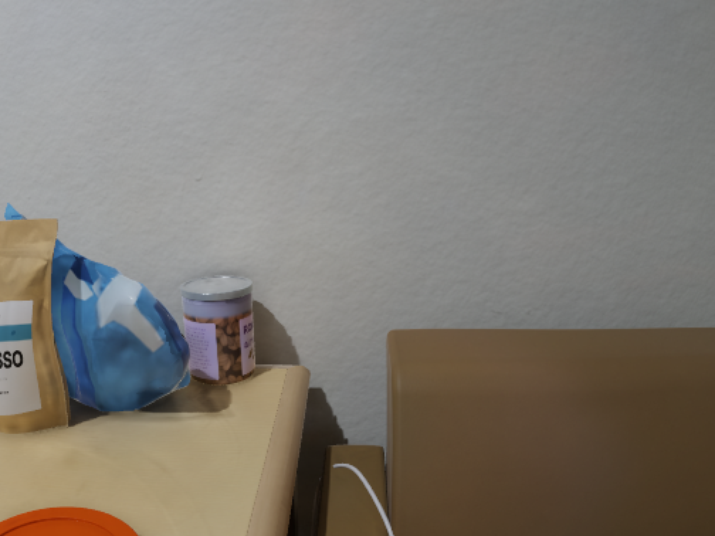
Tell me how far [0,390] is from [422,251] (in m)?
0.52

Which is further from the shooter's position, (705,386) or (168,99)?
(168,99)

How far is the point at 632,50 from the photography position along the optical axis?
0.66 metres

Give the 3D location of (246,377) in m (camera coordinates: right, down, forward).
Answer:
(-0.132, 0.131, 0.654)

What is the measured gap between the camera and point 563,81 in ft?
2.19

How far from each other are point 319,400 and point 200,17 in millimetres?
526

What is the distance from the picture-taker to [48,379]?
500 mm

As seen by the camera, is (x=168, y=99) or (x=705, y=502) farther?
(x=168, y=99)

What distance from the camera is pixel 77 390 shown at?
0.57 meters

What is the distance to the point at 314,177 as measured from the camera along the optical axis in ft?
2.26

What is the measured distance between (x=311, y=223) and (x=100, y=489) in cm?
40.6

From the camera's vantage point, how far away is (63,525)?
35.1cm

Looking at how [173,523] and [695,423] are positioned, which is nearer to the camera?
[173,523]

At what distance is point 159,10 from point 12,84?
0.23 m

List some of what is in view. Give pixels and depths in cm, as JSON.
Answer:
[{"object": "jar", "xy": [207, 321], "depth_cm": 61.9}, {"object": "brown paper pouch", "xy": [0, 350], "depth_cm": 47.3}]

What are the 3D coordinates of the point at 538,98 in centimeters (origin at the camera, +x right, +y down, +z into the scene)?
(23.0, -21.4, 67.3)

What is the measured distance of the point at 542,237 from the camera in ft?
2.34

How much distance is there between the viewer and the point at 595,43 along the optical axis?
0.66 metres
